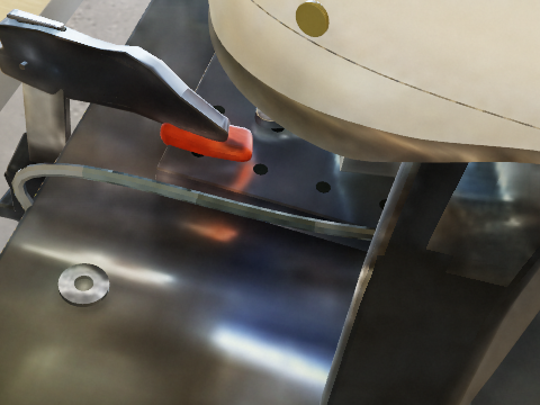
Query: Which is farther out, the surface at <533, 228> or the surface at <217, 358>?
Result: The surface at <217, 358> is further.
Query: Need depth of the washer at <84, 296> from the camera.
Result: Maybe 337 mm.
Query: What's the depth to the surface at <120, 390>?
Result: Around 317 mm.
Query: Camera distance of the surface at <260, 167>?
Result: It's about 375 mm away.
Query: What is the distance between the camera and the surface at <231, 383>?
Result: Roughly 324 mm from the viewpoint.
Query: Quick one: depth of the surface at <87, 226>?
Result: 361 mm, roughly.
Query: Say whether the surface at <402, 119> is located less than 400 mm from the camera that shot this. Yes or no?
Result: Yes
